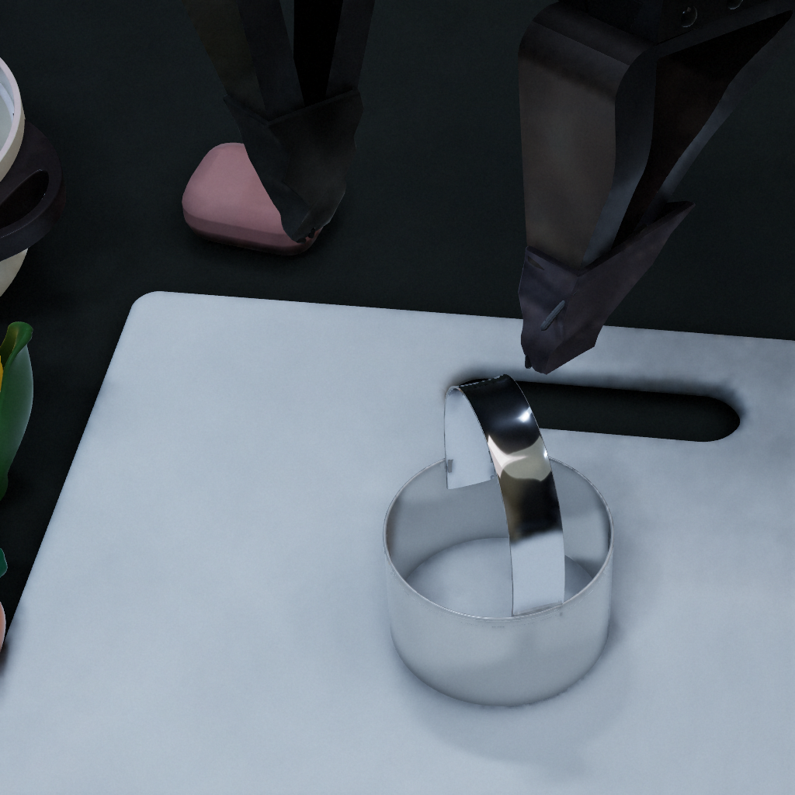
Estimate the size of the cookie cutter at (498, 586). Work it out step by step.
Actual span ~ 8.2 cm
Opposite edges: (498, 375), (498, 706)
Span in the image = 706 - 375 = 331 px
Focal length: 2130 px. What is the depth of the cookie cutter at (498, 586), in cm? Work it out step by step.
Distance = focal length * actual span / span in the image = 2130 * 8.2 / 331 = 52.8 cm
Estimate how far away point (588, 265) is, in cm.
35.4
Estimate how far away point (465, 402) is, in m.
0.510
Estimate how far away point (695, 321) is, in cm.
62.1
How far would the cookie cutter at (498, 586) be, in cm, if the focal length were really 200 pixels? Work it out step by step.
Distance = focal length * actual span / span in the image = 200 * 8.2 / 331 = 5.0 cm
